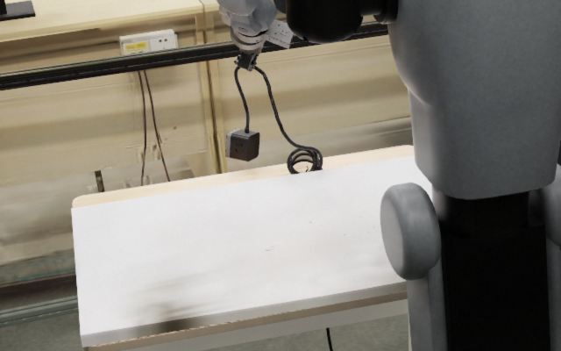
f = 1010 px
Which sits closer to the camera, the point at x=541, y=202 or the black cube power strip at x=245, y=146, in this frame?
the point at x=541, y=202
Which sits closer to the camera, the point at x=263, y=39 or the point at x=522, y=79, in this frame?
the point at x=522, y=79
Distance of the point at x=527, y=177 from the lens, in feet? Don't use digits.
four feet
how far away is the point at x=555, y=91 from the camera in this shot
(Unit: feet) Don't use digits.
four feet
Estimate the distance that separates the point at x=522, y=79 and the black cube power strip at x=245, y=146. (Unit: feet) Don't use digits.
three feet
Let me check the distance from the point at x=458, y=222 to the point at x=388, y=7. (Unit: feet) Don't use digits.
one foot
Could you work out the distance between the point at x=263, y=39 and the point at x=555, y=91, in feet? Don't use digits.
three feet
